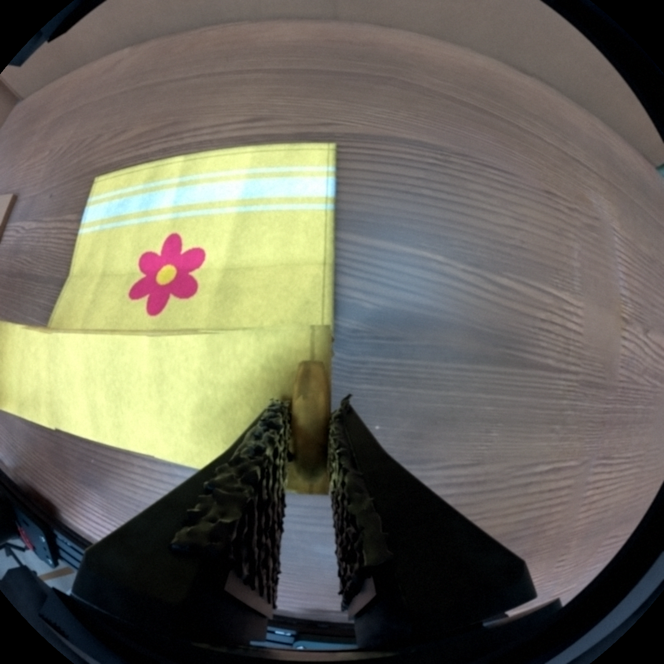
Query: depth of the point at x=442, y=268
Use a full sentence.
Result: The photo places the point at x=442, y=268 at a depth of 21.4 cm.
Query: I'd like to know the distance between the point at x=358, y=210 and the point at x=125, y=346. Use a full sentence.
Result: The direct distance between the point at x=358, y=210 and the point at x=125, y=346 works out to 19.0 cm.
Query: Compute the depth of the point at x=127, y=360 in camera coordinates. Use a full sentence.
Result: The distance between the lens and the point at x=127, y=360 is 12.3 cm.
